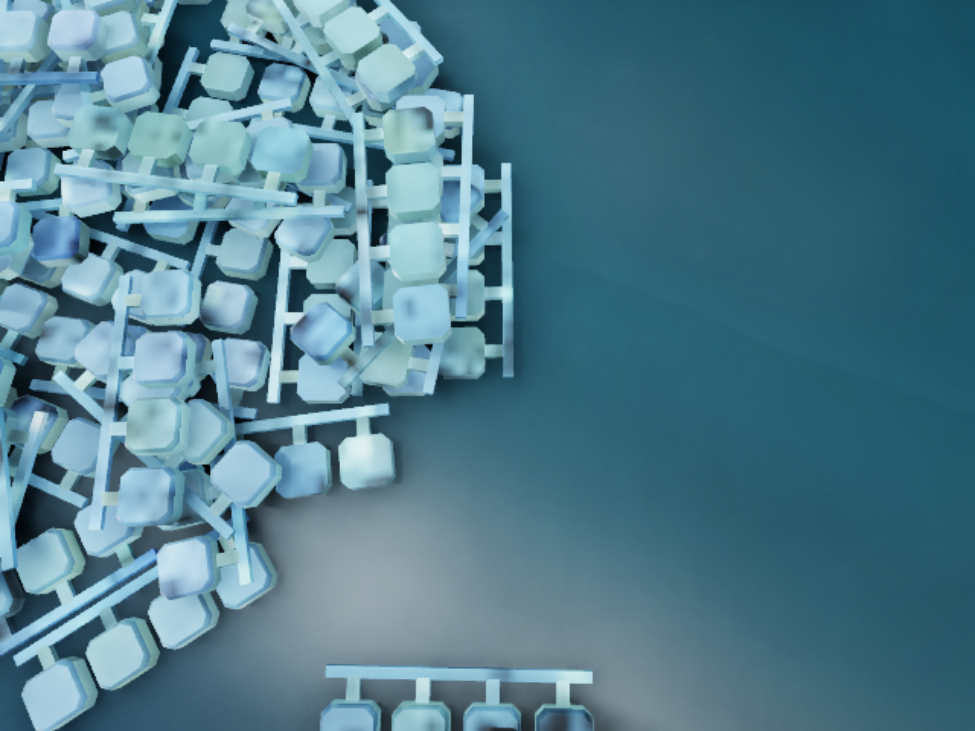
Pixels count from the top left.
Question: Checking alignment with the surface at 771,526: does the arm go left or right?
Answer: From what I can see, right.

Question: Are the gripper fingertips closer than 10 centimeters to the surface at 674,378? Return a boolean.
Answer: true

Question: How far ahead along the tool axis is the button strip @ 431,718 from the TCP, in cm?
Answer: 1.9 centimeters along the approach axis.

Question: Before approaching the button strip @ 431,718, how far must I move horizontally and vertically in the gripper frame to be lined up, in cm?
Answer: Shift 1.4 centimeters to the left and 1.0 centimeters down.

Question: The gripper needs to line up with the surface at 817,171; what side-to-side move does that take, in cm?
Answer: Just about 7.1 centimeters to the right.

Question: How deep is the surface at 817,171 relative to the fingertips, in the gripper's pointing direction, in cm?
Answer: Approx. 8.3 centimeters.

